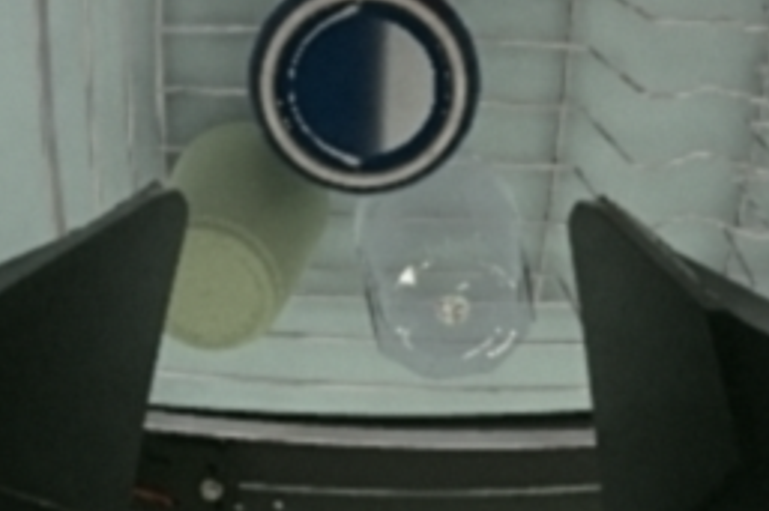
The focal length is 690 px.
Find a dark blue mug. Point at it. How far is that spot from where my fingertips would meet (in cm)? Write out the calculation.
Where the fingertips would meet: pixel (373, 179), depth ≈ 14.2 cm
Dark blue mug: pixel (336, 49), depth ≈ 23.0 cm
Ahead = object depth − fingertip depth = 23.0 − 14.2 = 8.8 cm
Right of the fingertips ≈ -1.3 cm
Down from the fingertips ≈ -4.4 cm
Straight-line distance = √(ahead² + right² + down²) = √(8.8² + (-1.3)² + (-4.4)²) = 9.9 cm
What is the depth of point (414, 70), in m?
0.232
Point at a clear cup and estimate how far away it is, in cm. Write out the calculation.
Position in the image: (465, 249)
Edges: (365, 281), (523, 250)
Apparent span = √((523 − 365)² + (281 − 250)²) = 161 px
Physical span ≈ 6.2 cm
Depth = focal length × physical span ÷ apparent span = 690 × 6.2 ÷ 161 = 26.6 cm
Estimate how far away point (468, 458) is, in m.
0.418
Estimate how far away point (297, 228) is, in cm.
27.9
